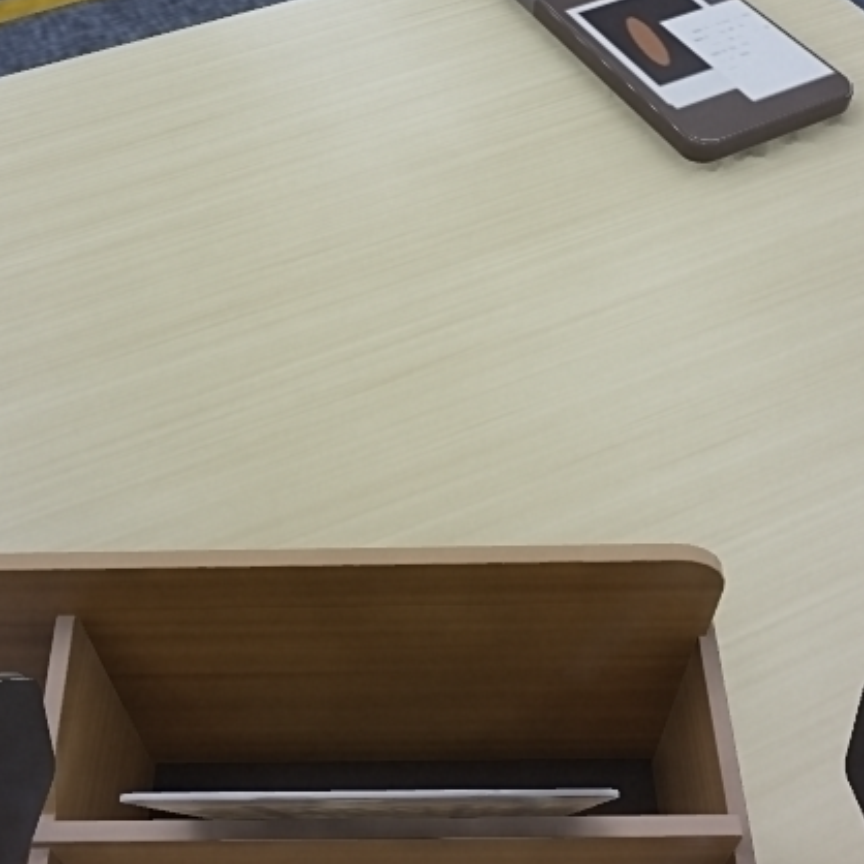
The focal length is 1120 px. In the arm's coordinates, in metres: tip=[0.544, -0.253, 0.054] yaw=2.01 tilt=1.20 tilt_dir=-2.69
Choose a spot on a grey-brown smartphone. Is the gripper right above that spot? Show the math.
Grey-brown smartphone: pixel (689, 67)
Spot straight below the gripper: (450, 797)
Offset right in the image ≈ 0.098 m
Offset up in the image ≈ 0.313 m
Image right, in the arm's axes = (cos(yaw), sin(yaw)) = (cos(2.01), sin(2.01)) = (-0.425, 0.905)
Image up, in the arm's axes = (-sin(yaw), cos(yaw)) = (-0.905, -0.425)
Move = offset right · image right + offset up · image up = 0.098 · (-0.425, 0.905) + 0.313 · (-0.905, -0.425) = (-0.325, -0.044) m
Goal = tip + move = (0.544, -0.253) + (-0.325, -0.044) = (0.219, -0.297) m
Length of the move = √((-0.325)² + (-0.044)²) = 0.328 m
Lined up (within 0.02 m)? 0.328 ≥ 0.02, so no
